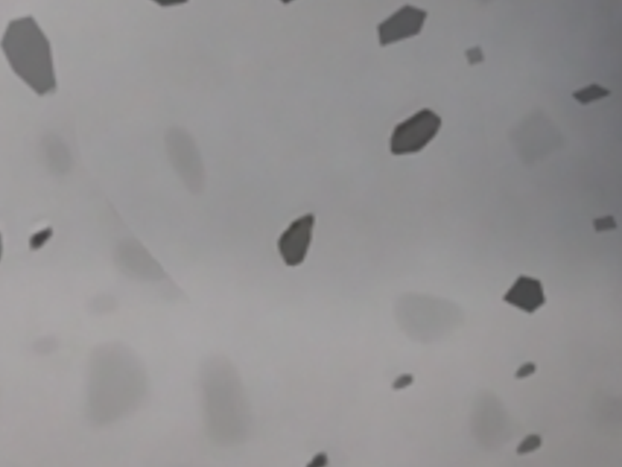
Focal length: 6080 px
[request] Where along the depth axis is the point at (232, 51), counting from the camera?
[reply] The distance between the camera and the point at (232, 51) comes out to 1.45 m.
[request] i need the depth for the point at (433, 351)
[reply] The picture puts the point at (433, 351) at a depth of 1.43 m.
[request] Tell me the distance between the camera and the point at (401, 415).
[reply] The camera depth at the point at (401, 415) is 1.43 m.
